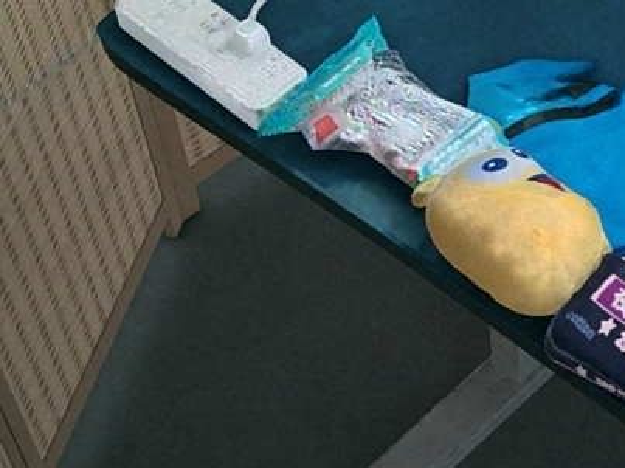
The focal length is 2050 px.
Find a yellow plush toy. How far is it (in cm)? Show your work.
Pixel: (543, 227)
Opposite edges: (446, 173), (583, 283)
Size in the image = √((583 - 446)² + (283 - 173)²) = 176 px
Actual size ≈ 15.2 cm
Distance = focal length × actual size / size in the image = 2050 × 15.2 / 176 = 177.0 cm
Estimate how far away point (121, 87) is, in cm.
255.3
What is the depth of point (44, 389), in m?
2.502
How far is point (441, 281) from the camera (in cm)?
179.5
